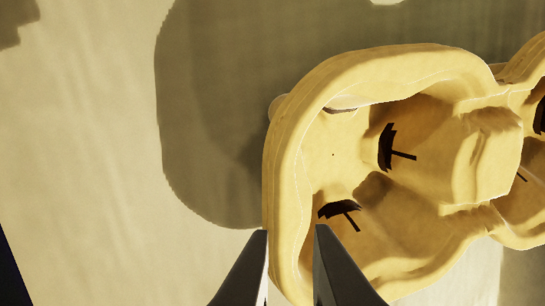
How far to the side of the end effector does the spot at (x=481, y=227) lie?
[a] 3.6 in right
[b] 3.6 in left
[a]
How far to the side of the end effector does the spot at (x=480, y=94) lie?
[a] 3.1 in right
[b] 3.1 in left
[a]
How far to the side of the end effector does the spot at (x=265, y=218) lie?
0.3 in left
